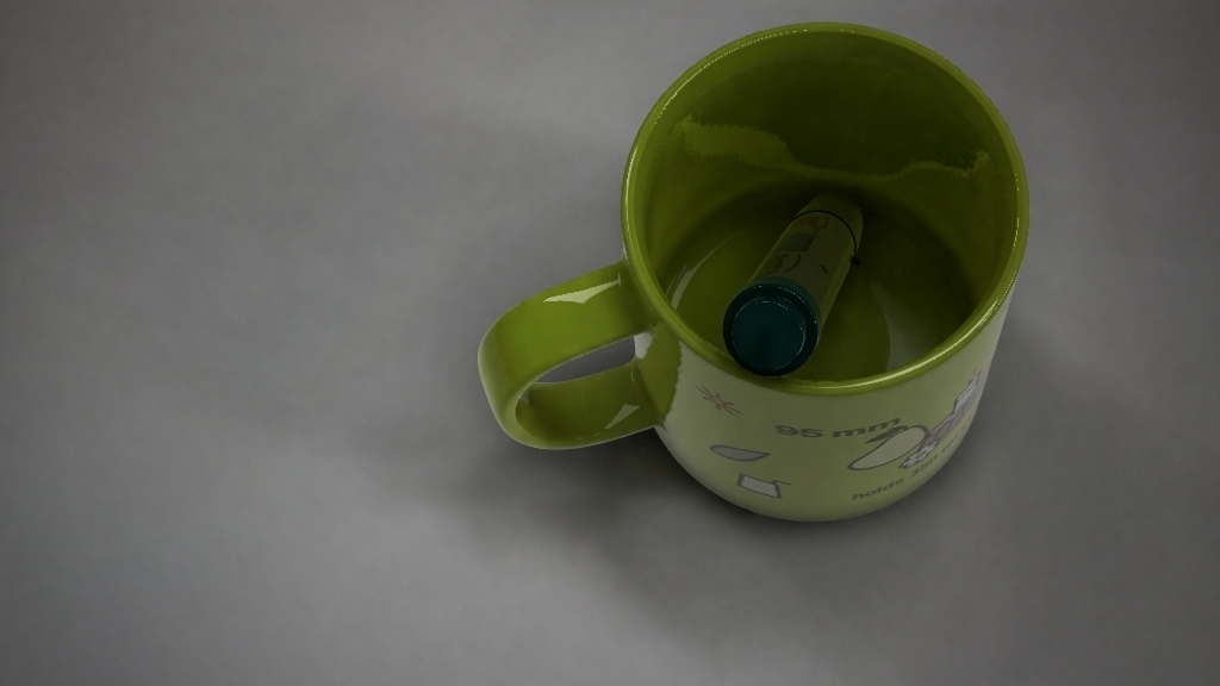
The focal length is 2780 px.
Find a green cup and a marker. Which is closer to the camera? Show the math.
Green cup: at (945, 318), depth ≈ 66.5 cm
Marker: at (798, 304), depth ≈ 55.9 cm
Comparison: 55.9 < 66.5
Answer: marker
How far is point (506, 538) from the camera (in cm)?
65.9
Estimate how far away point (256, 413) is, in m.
0.672
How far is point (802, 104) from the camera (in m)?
0.628
